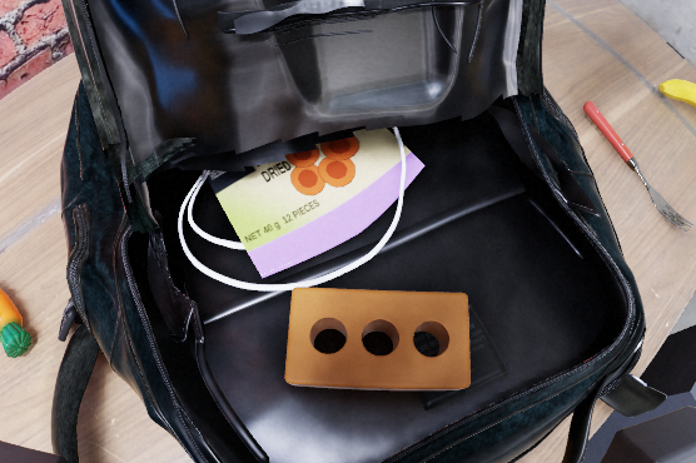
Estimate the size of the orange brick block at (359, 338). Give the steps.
Physical span ≈ 9.9 cm
Endpoints: (288, 336), (469, 343)
Span in pixels = sqrt((469 - 288)^2 + (343 - 336)^2) = 181 px
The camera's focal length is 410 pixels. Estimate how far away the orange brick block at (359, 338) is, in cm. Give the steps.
Depth = focal length * physical span / span in pixels = 410 * 9.9 / 181 = 22.4 cm
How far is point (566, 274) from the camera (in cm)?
25.8
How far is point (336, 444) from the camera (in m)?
0.207
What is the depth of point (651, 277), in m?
0.336
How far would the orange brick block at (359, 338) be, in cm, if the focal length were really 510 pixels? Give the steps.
Depth = focal length * physical span / span in pixels = 510 * 9.9 / 181 = 27.9 cm
